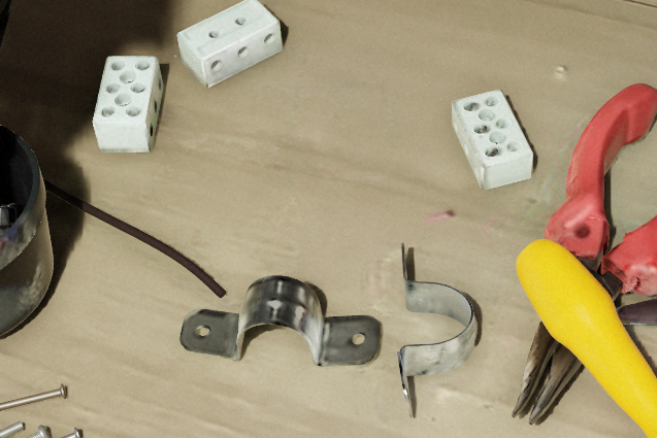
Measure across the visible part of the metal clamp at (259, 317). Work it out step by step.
True span ≈ 6.9 cm
Opposite edges: (188, 313), (380, 326)
Span in the image = sqrt((380 - 188)^2 + (326 - 313)^2) = 192 px
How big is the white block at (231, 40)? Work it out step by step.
True span ≈ 4.3 cm
Opposite edges: (184, 64), (277, 18)
Span in the image = sqrt((277 - 184)^2 + (64 - 18)^2) = 104 px
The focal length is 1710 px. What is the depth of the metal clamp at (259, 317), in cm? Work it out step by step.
Depth = focal length * true span / span in the image = 1710 * 6.9 / 192 = 61.5 cm
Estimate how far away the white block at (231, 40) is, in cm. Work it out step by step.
Depth = focal length * true span / span in the image = 1710 * 4.3 / 104 = 70.7 cm
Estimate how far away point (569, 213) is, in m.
0.612
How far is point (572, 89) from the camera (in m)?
0.686
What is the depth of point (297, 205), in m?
0.650
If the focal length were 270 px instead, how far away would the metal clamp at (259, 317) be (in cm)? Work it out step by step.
Depth = focal length * true span / span in the image = 270 * 6.9 / 192 = 9.7 cm
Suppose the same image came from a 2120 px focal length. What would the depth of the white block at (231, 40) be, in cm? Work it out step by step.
Depth = focal length * true span / span in the image = 2120 * 4.3 / 104 = 87.7 cm
